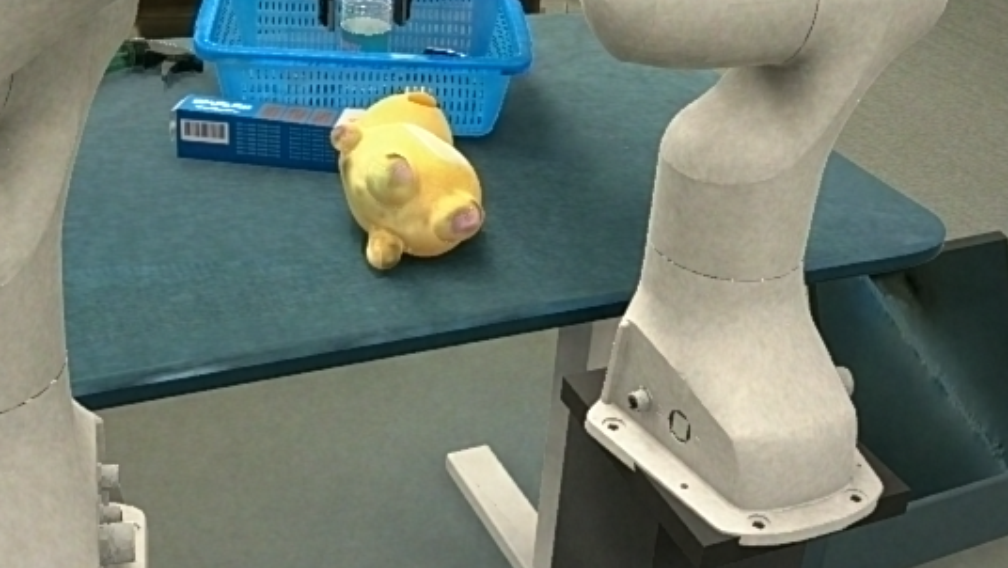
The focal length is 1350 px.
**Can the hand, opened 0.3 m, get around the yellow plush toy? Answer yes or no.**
yes

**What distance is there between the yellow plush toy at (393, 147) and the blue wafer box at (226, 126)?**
0.24 m

